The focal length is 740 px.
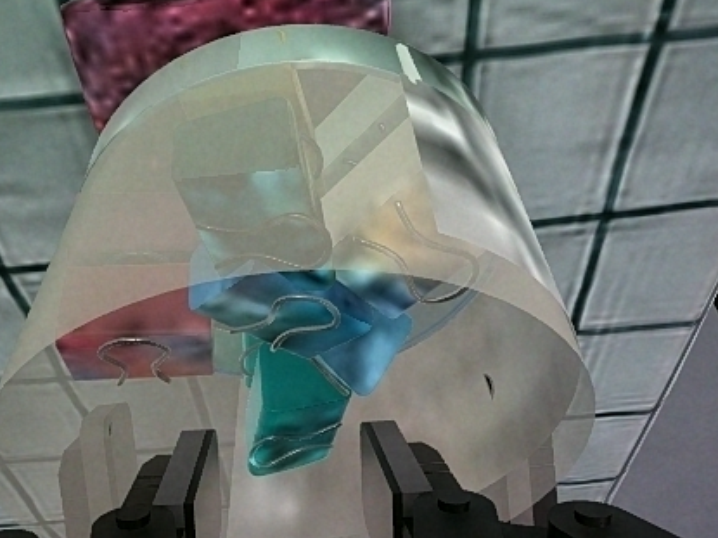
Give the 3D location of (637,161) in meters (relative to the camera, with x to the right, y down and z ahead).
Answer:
(0.064, -0.025, 0.179)

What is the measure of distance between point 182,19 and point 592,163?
9.9 cm

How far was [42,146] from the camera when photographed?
0.16 metres

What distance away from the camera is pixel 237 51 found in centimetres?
12.8

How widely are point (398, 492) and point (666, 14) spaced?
106mm

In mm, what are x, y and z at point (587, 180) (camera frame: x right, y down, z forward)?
(53, -21, 180)

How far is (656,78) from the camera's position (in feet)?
0.53

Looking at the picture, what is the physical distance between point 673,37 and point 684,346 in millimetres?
113

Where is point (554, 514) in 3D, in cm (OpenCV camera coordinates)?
(2.7, 3.5, 10.8)

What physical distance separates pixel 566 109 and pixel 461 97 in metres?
0.04

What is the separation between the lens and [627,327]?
0.23 metres

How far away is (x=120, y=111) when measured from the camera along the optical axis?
0.14 metres

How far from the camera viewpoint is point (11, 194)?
0.17 m

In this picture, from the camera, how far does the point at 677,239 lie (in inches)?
7.83

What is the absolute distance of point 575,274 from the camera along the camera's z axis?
205 mm

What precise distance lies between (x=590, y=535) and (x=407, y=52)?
0.09 meters

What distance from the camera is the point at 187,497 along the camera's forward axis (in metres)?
0.12
